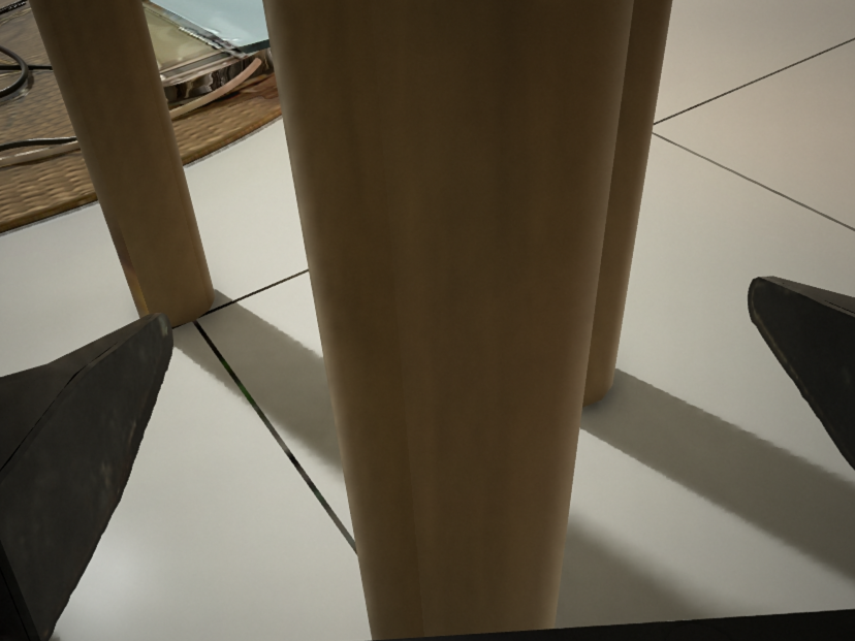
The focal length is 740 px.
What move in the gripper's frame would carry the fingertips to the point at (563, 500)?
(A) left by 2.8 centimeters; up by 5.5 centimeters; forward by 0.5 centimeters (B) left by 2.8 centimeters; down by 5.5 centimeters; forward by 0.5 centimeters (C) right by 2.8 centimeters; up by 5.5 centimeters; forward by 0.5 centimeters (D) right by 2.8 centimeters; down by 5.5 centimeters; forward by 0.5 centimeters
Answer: (D)
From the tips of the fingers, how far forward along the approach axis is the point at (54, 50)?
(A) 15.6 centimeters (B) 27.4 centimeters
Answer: (B)
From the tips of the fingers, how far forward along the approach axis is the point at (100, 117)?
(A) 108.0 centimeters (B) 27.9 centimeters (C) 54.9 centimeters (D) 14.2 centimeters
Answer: (B)
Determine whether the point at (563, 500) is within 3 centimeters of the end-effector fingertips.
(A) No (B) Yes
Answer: (A)
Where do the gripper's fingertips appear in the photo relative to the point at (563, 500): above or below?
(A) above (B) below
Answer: (A)
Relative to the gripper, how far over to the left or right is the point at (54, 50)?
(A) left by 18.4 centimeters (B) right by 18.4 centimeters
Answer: (A)
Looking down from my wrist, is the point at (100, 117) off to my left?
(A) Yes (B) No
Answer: (A)
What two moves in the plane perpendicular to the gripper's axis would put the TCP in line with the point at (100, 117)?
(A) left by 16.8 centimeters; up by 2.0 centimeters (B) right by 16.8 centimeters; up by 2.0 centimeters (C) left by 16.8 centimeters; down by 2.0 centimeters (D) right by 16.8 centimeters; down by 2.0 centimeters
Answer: (C)
